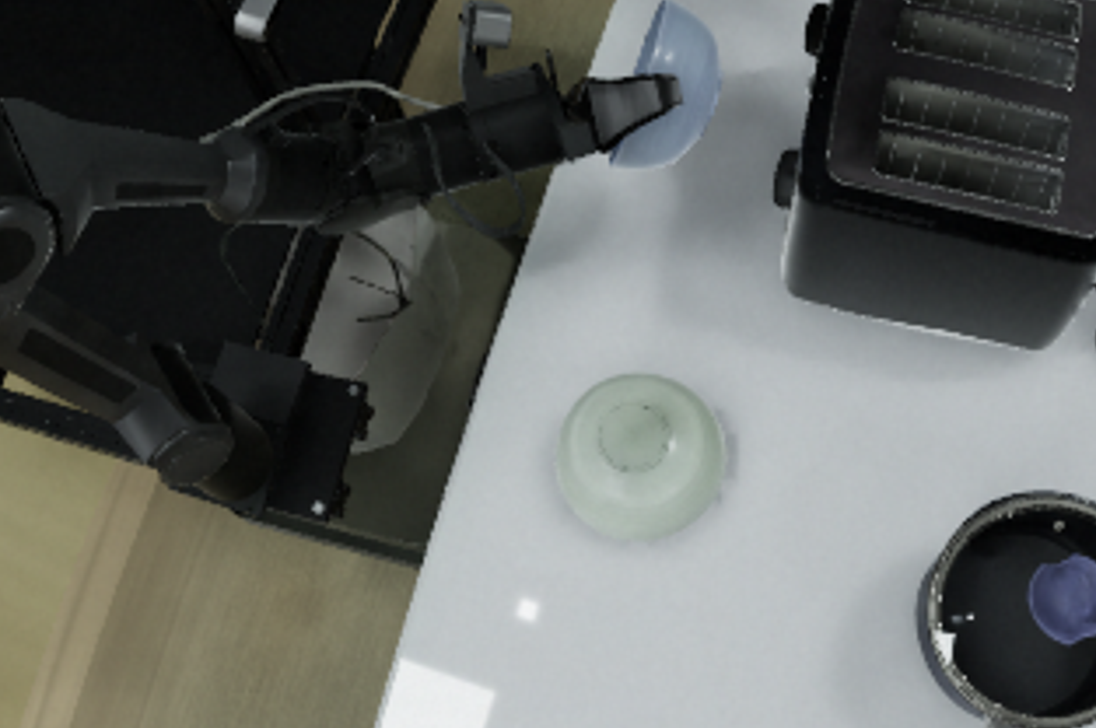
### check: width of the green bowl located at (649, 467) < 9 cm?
no

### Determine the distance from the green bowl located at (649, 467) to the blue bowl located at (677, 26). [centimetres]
about 30.7 cm

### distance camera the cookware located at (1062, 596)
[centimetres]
about 61.8 cm

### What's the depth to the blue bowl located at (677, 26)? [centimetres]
about 69.8 cm

